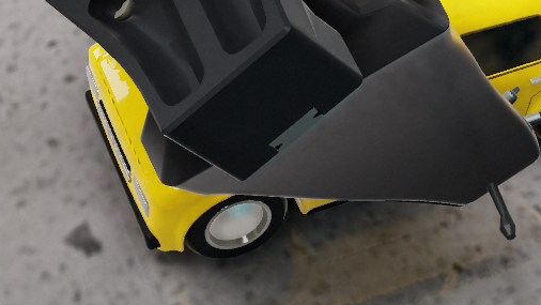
Prompt: the spot at pixel x=21, y=26 further from lens than the spot at pixel x=449, y=59
(Y/N)
Response: Y.

Prompt: Could you estimate how far the spot at pixel x=124, y=203 is from the camera?
Response: 37.7 centimetres.

Prompt: depth of the spot at pixel x=256, y=176
Response: About 30.2 centimetres.

Prompt: What depth does the camera see the spot at pixel x=359, y=170 at?
Response: It's roughly 31.7 centimetres from the lens.

Prompt: Measure the spot at pixel x=449, y=59 to the spot at pixel x=63, y=96, straight line.
Response: About 12.3 centimetres.

